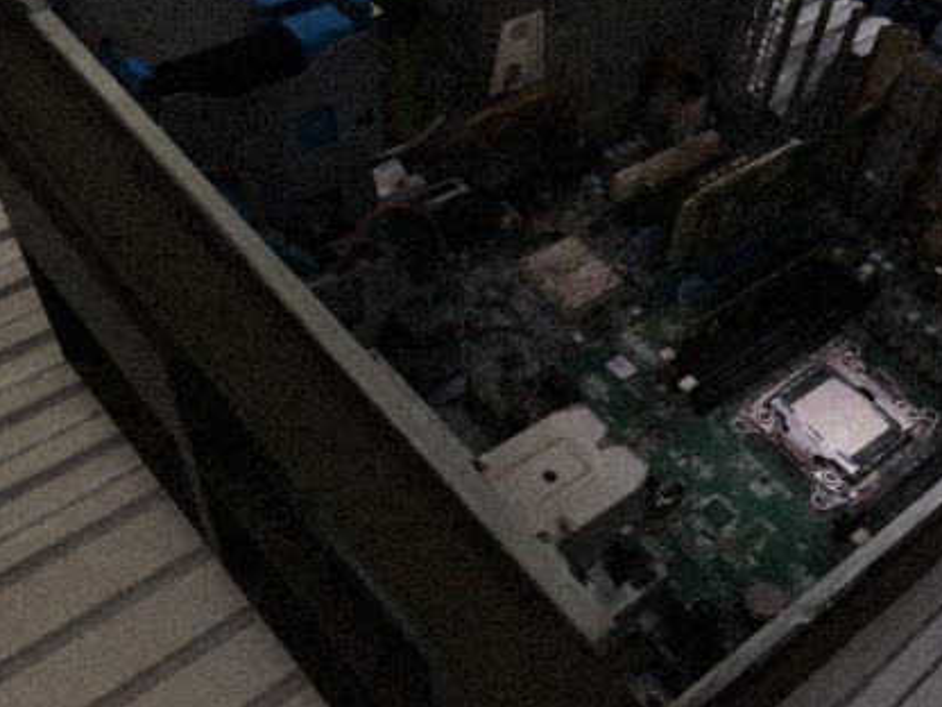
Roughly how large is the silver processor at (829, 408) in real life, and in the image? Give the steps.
Physical size ≈ 5.3 cm
Edge pixels: (800, 383), (877, 448)
Size in the image = √((877 - 800)² + (448 - 383)²) = 101 px
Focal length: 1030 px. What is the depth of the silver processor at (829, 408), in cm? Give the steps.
Distance from the camera = focal length · physical size / size in the image = 1030 · 5.3 / 101 = 54.0 cm
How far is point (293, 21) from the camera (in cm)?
45.7
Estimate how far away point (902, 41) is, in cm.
56.8
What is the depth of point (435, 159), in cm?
53.2
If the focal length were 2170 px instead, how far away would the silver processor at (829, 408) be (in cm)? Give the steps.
Distance from the camera = focal length · physical size / size in the image = 2170 · 5.3 / 101 = 113.9 cm
